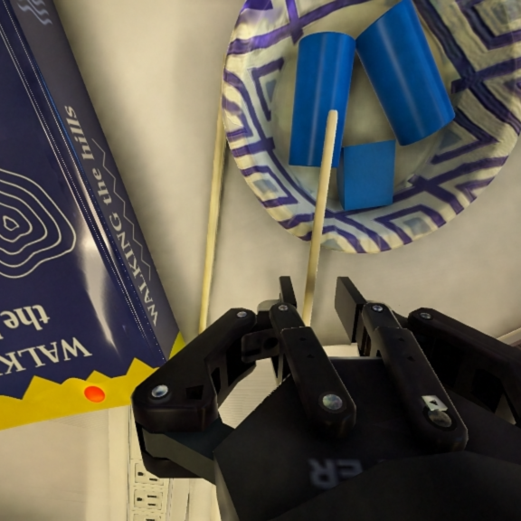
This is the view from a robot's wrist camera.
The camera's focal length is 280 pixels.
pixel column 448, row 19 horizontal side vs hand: right
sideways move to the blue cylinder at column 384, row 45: right 2.9 cm
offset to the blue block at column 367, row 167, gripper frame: right 3.1 cm, up 7.0 cm and forward 1.6 cm
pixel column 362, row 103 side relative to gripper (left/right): right
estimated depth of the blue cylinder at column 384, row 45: 13.5 cm
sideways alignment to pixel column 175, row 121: left 8.3 cm
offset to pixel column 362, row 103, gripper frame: right 2.9 cm, up 10.6 cm and forward 3.4 cm
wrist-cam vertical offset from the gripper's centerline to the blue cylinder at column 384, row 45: up 12.6 cm
